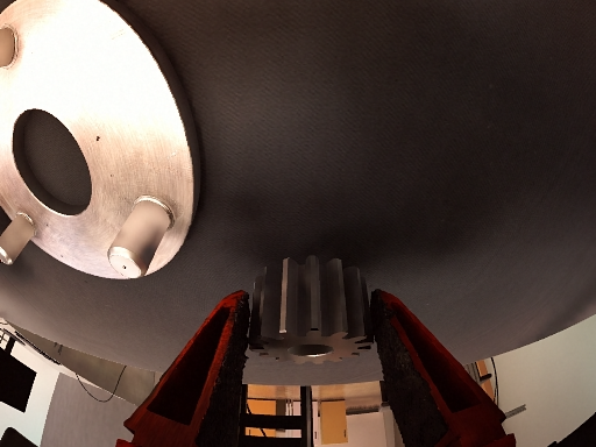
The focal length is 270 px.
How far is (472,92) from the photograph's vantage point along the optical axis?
66 millimetres

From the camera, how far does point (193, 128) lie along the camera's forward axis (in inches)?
2.94

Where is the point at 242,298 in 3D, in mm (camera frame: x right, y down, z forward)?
(-18, 25, 84)

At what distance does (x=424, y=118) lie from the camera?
0.074 metres

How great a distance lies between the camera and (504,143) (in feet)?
0.251

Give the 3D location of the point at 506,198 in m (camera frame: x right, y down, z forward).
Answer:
(0.093, -0.011, 0.093)

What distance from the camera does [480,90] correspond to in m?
0.065

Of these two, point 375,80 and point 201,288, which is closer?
point 375,80

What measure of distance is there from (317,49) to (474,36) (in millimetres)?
49

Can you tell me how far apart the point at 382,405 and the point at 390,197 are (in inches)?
52.64

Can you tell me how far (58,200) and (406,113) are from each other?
151 mm

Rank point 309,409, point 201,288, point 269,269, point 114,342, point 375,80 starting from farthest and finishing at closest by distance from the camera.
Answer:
point 309,409 → point 114,342 → point 201,288 → point 269,269 → point 375,80

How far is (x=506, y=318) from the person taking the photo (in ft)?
0.583

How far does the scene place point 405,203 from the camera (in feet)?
0.314

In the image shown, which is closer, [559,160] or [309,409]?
[559,160]

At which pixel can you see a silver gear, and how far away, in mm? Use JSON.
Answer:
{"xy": [305, 307], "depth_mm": 77}

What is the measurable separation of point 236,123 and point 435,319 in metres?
0.174

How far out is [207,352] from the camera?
0.069m
